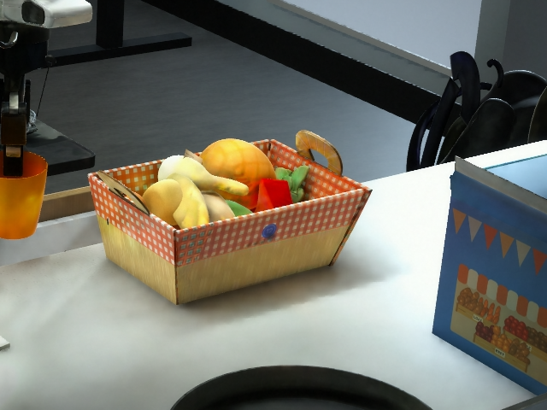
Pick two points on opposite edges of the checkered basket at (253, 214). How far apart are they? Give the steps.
Real span ~ 30.8 cm
Endpoints: (103, 244), (372, 191)
Span in pixels = sqrt((372 - 103)**2 + (244 - 191)**2) = 274 px
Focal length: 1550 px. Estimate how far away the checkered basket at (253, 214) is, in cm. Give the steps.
Depth = focal length * real span / span in pixels = 1550 * 30.8 / 274 = 174.2 cm
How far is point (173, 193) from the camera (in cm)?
170.5
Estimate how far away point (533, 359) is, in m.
1.53
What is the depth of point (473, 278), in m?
1.58
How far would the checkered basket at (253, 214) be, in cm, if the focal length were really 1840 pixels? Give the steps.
Depth = focal length * real span / span in pixels = 1840 * 30.8 / 274 = 206.8 cm
